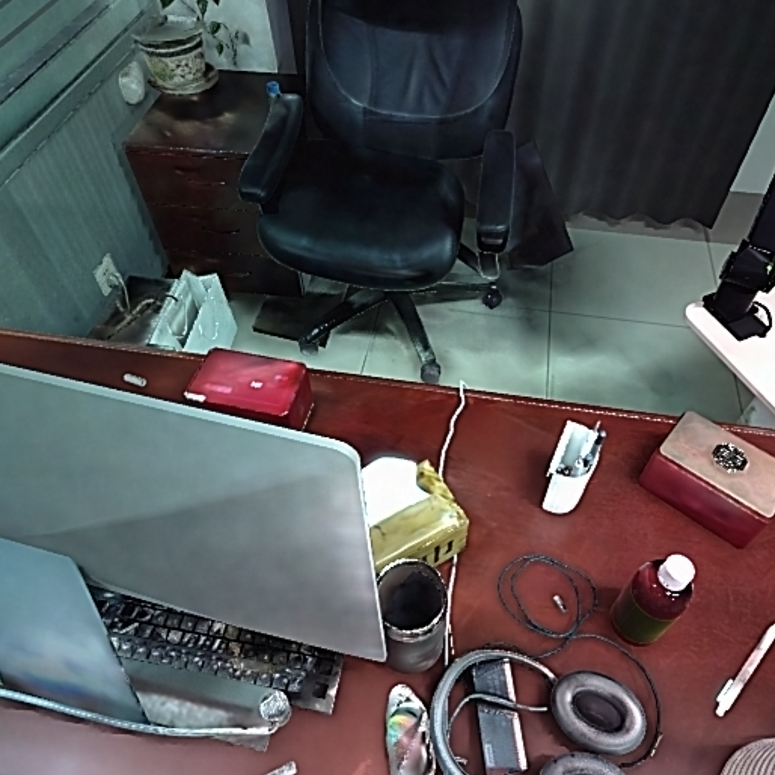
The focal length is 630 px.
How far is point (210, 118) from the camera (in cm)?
175.3
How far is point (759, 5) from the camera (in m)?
1.714
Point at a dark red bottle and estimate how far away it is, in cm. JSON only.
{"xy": [638, 605], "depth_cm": 67.7}
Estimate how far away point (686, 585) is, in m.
0.653
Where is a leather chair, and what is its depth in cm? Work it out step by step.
Pixel: (353, 198)
Opposite edges: (249, 155), (511, 108)
Size in pixels = √((511 - 249)² + (155 - 108)²) = 266 px
True size ≈ 71.3 cm
Distance from the camera = focal length × true size / size in pixels = 630 × 71.3 / 266 = 168.9 cm
